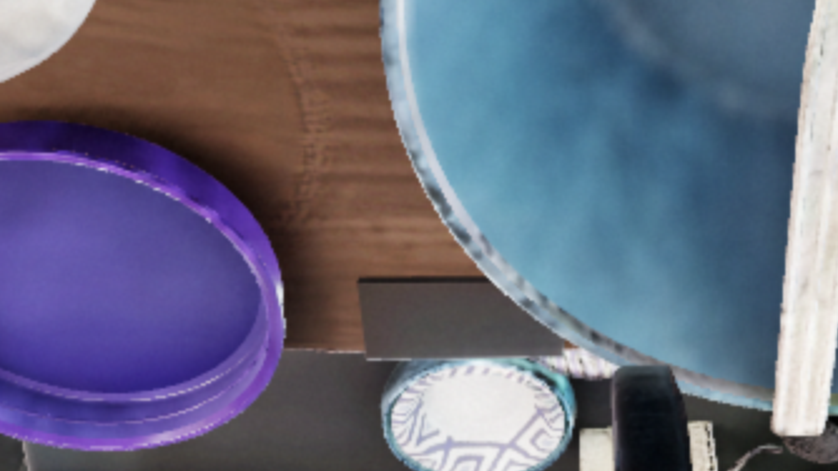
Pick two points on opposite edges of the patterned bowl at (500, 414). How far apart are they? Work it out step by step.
Physical span ~ 16.5 cm
Edges: (392, 422), (563, 422)
Apparent span = 563 - 392 = 171 px
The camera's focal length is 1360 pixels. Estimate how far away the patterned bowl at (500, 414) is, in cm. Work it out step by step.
Distance from the camera = focal length * physical span / apparent span = 1360 * 16.5 / 171 = 131.2 cm
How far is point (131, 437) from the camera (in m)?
0.337
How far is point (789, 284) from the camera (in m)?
0.252
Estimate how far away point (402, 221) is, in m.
0.312
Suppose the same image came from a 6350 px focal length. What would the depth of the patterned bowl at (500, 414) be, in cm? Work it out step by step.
Distance from the camera = focal length * physical span / apparent span = 6350 * 16.5 / 171 = 612.7 cm
